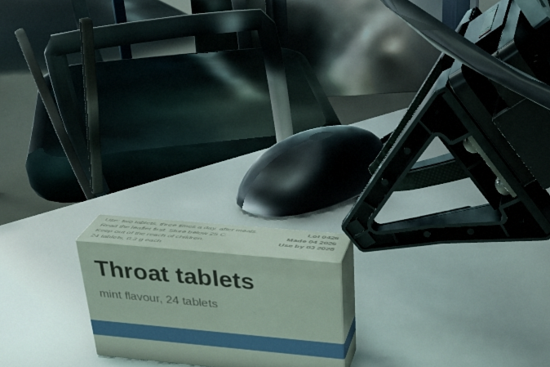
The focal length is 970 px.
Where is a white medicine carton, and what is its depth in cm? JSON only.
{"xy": [233, 300], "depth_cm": 42.1}
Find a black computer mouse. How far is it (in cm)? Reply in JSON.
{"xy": [324, 163], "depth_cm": 57.3}
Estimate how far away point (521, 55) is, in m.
0.307
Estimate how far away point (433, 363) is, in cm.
44.5
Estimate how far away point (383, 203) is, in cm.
36.4
